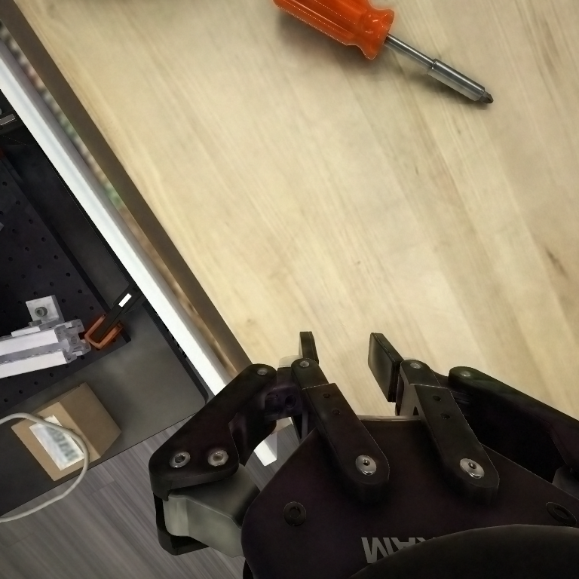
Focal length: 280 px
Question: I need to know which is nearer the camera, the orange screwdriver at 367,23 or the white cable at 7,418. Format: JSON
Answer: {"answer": "orange screwdriver"}

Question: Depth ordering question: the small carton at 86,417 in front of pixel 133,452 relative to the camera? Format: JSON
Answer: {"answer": true}

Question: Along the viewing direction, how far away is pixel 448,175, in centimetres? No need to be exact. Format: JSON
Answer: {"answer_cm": 24}

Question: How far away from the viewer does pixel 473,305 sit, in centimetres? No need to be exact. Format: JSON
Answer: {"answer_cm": 26}

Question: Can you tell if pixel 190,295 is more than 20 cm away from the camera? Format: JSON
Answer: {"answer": true}

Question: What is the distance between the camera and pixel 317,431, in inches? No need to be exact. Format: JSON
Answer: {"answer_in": 3}

